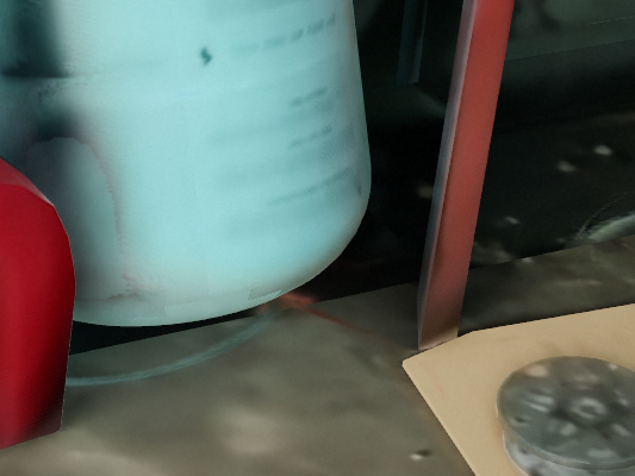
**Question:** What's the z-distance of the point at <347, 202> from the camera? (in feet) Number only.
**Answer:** 5.1

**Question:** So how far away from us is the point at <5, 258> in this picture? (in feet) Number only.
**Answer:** 4.7

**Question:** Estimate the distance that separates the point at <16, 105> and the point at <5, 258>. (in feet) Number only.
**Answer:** 0.3

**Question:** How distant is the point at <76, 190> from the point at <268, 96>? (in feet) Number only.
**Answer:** 0.4

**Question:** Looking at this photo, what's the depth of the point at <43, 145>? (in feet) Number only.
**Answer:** 4.9

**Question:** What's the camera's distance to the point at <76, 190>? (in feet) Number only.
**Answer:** 4.9

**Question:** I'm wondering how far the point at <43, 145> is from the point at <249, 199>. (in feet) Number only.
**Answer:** 0.4

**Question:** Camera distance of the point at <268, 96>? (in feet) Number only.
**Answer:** 4.9

